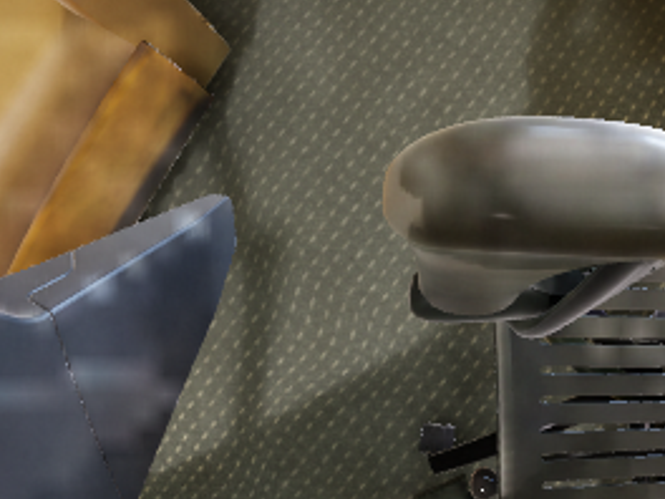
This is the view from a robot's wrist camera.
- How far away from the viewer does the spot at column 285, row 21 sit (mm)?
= 1046
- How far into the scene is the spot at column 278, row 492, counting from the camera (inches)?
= 39.9
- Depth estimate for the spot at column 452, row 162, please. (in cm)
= 7.6
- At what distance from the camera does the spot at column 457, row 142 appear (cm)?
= 7.7
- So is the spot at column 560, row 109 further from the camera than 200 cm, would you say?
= No.
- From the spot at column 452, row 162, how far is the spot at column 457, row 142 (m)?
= 0.003
